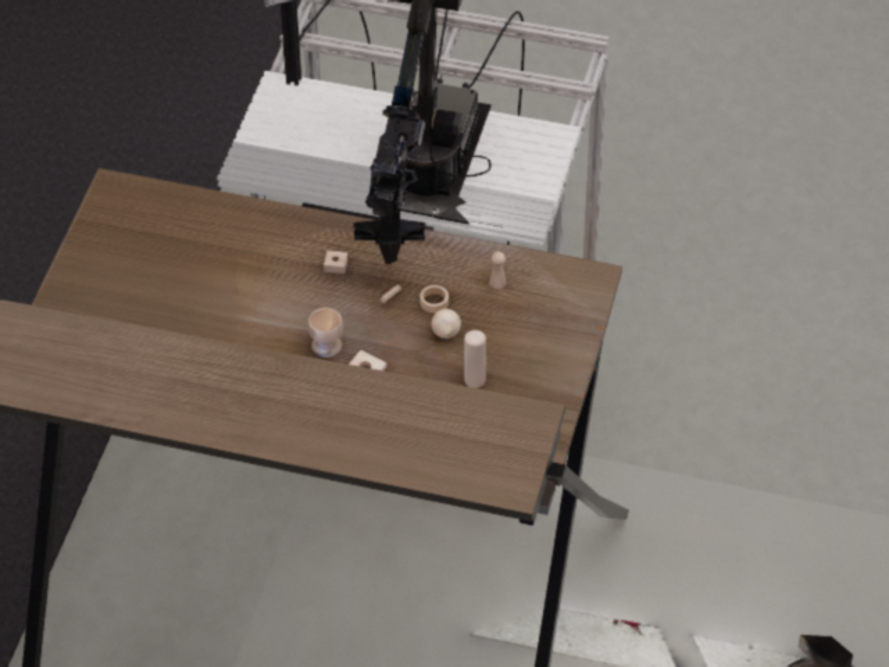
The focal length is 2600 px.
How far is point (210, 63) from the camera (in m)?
5.080
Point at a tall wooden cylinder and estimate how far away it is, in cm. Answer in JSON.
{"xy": [470, 353], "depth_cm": 355.0}
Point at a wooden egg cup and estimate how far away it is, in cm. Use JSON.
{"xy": [322, 345], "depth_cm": 363.8}
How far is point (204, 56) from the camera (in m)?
5.093
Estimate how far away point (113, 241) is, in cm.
379.1
